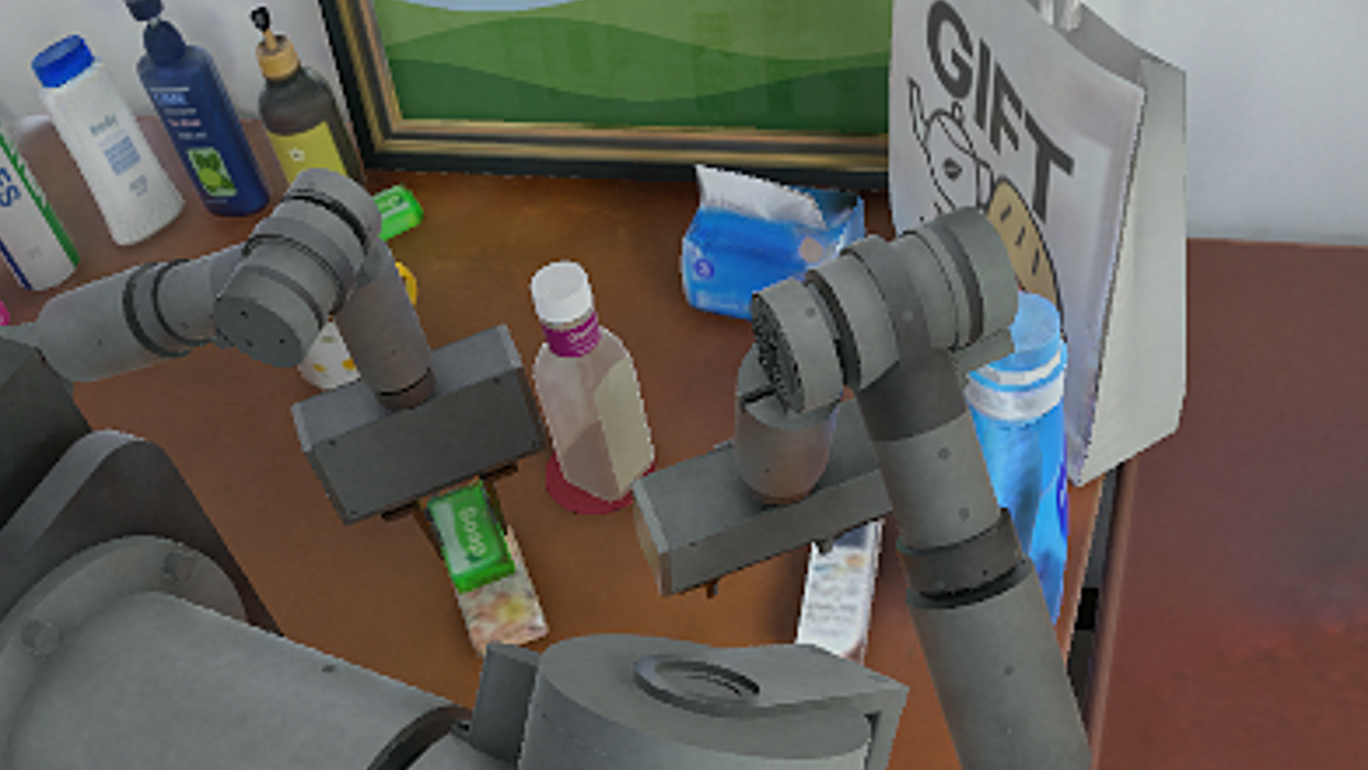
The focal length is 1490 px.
- Which has the larger distance to the camera, the dark blue pump bottle near (208, 110) or the small green package near (463, 516)?
[a] the small green package
[b] the dark blue pump bottle
- b
- What's the depth to the plastic drink bottle near (607, 414)?
[a] 5.595 m
[b] 1.880 m
[c] 3.243 m
[d] 1.090 m
- d
- What distance is the white lotion bottle near (141, 208) from the camera at?
[a] 1.461 m
[b] 1.029 m
- a
- Does the plastic drink bottle near (607, 414) measure wider than 0.03 m across?
[a] No
[b] Yes
- b
